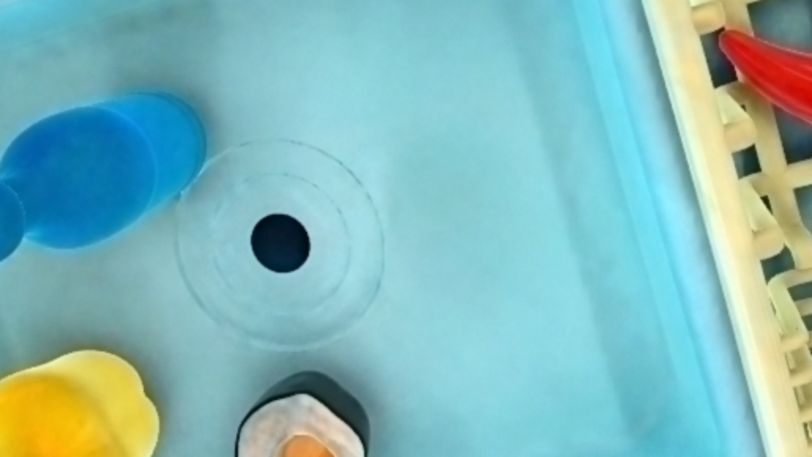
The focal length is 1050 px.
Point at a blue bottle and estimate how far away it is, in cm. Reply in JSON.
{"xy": [130, 166], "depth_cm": 23.8}
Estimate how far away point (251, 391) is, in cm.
31.2
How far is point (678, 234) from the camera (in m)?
0.230
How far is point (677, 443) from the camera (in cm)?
27.4
